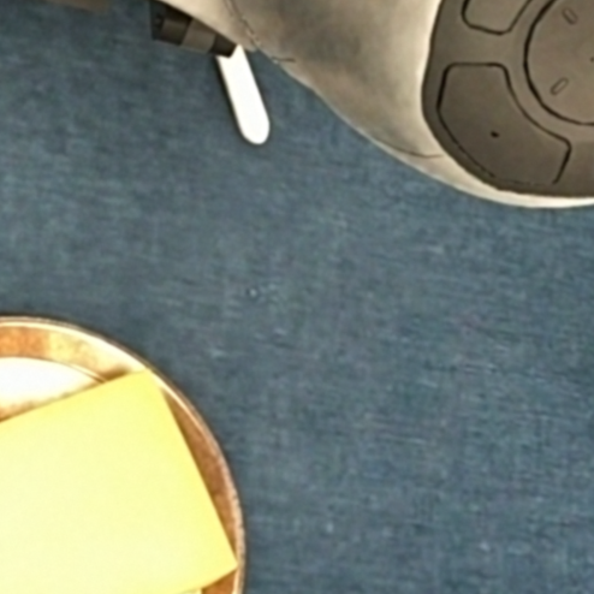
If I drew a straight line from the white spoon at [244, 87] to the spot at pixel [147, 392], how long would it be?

13.2 centimetres.

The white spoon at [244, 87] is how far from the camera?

89.0 centimetres.

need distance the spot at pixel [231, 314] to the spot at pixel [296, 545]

8.0 centimetres.

